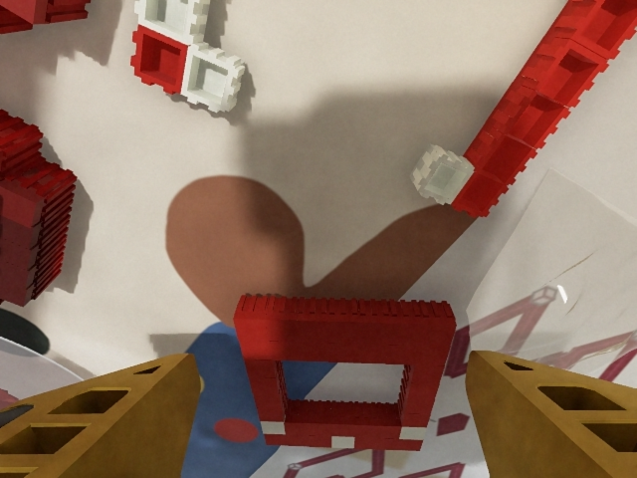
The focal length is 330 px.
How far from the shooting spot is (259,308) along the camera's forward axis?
0.09 meters

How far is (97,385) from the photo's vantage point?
7.1 centimetres

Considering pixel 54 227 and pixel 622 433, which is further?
pixel 54 227

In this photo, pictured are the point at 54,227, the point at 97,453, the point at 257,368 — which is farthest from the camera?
the point at 257,368

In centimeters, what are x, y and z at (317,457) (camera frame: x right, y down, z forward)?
(-0.1, 9.9, 14.9)

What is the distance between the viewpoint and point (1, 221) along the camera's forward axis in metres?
0.07

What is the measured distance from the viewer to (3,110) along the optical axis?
2.70 inches

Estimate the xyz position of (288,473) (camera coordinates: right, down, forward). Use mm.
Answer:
(-15, 113, 160)

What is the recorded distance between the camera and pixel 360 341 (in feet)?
0.29

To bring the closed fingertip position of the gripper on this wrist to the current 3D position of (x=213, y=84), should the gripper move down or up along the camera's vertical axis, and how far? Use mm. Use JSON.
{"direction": "up", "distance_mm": 63}

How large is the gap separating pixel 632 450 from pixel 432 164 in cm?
6.0

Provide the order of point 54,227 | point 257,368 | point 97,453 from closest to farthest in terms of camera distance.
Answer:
point 97,453 → point 54,227 → point 257,368

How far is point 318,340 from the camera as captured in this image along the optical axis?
9.0 cm

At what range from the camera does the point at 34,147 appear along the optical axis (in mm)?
70

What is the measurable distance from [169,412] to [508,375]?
77 mm

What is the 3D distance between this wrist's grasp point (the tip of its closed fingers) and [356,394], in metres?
0.04

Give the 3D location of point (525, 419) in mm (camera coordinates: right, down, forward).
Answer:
(39, 34, 63)

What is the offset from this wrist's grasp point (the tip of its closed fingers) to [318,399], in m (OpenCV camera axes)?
(-0.004, 0.025, 0.031)

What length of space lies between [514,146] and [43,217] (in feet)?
0.33

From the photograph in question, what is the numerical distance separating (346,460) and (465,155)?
0.14m

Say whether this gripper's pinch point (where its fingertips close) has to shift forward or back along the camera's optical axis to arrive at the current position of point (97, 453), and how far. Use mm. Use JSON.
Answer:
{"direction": "back", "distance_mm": 40}

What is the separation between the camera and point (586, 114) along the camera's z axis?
0.06 meters

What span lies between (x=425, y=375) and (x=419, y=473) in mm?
93

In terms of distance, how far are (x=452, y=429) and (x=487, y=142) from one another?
4.70 inches

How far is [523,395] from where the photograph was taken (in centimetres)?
6.3

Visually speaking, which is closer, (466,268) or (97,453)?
(97,453)

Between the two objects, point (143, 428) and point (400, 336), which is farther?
point (400, 336)
